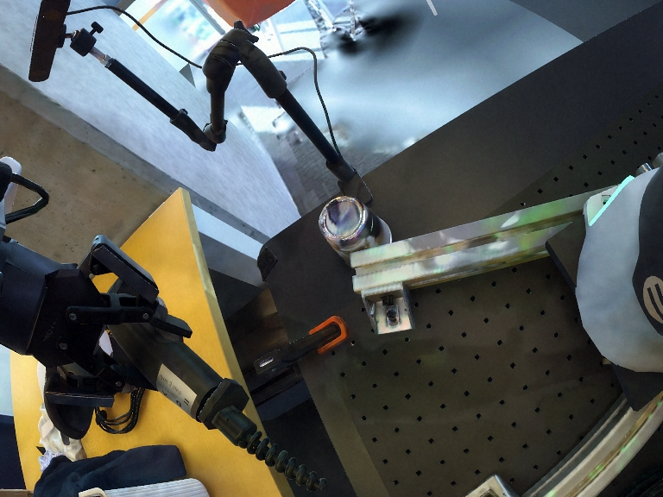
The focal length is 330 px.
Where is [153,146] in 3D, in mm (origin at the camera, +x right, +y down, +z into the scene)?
(-357, -205, 575)

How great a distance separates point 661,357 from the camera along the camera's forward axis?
0.135m

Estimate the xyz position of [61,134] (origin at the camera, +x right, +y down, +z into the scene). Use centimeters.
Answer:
(-42.1, -17.8, 37.4)

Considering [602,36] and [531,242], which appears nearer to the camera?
[531,242]

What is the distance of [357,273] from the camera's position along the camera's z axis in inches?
12.86

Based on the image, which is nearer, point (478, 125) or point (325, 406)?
point (325, 406)

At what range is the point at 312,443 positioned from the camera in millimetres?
1081

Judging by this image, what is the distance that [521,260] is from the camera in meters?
0.276

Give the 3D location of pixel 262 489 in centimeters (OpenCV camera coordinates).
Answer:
(-8.5, 29.7, 32.6)

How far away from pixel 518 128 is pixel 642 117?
17.8 cm

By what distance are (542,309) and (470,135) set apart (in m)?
0.221

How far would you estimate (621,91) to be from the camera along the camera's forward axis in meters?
0.287

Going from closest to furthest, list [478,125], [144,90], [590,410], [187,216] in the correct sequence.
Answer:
[590,410] → [144,90] → [478,125] → [187,216]

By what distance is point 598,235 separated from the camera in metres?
0.193

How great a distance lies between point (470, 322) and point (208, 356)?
1.110ft

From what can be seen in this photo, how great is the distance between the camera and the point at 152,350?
22.7 centimetres

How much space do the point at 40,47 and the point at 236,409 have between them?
390mm

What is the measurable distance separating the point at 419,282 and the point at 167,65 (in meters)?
1.167

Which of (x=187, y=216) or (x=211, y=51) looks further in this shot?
(x=187, y=216)

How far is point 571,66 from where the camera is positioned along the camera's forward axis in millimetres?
328

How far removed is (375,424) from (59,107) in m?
0.610

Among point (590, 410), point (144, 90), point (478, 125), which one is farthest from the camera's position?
point (478, 125)

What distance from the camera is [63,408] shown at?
0.378m
